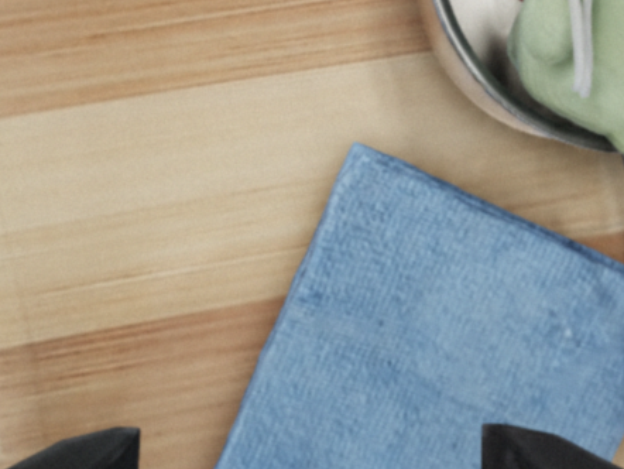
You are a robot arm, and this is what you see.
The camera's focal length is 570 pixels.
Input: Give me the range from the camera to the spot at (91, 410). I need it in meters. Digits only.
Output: 0.163
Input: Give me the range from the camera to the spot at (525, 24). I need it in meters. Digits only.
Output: 0.110
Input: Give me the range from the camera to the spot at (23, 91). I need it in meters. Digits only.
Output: 0.151
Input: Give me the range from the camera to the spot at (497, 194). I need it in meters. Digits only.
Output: 0.161
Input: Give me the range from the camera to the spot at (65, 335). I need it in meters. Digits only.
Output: 0.160
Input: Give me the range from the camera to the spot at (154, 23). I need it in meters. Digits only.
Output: 0.150
